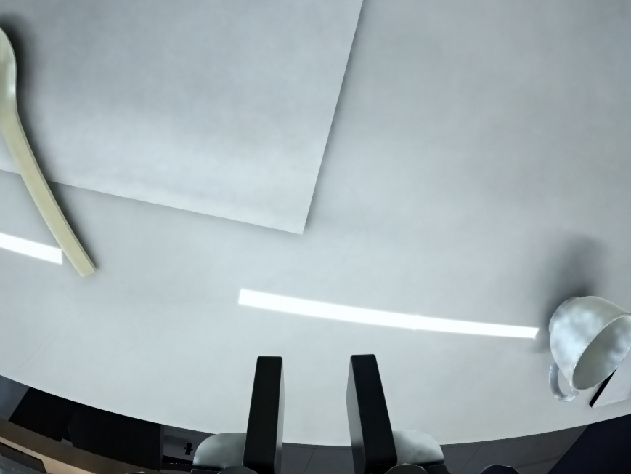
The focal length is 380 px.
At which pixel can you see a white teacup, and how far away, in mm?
(577, 336), 192 mm

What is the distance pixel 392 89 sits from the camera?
0.165 m

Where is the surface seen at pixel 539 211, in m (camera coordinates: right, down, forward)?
(0.134, -0.014, 0.199)

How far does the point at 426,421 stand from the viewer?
10.11 inches

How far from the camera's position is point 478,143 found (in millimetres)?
179

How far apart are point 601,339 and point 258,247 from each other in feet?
0.838

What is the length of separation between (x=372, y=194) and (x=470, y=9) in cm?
10.8

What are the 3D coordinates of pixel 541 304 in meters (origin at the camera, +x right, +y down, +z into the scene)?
(0.156, 0.048, 0.227)

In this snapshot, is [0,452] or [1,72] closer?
[1,72]

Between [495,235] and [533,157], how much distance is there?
0.050m

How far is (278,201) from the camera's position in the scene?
0.580 feet

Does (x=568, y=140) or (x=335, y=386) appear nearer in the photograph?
(x=568, y=140)

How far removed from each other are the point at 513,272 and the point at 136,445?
4.427 ft

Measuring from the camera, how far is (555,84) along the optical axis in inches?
6.69

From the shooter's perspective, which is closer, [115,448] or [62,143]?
[62,143]

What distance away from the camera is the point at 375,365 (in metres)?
0.101

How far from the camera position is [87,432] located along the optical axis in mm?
1047

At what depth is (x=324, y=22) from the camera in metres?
0.148
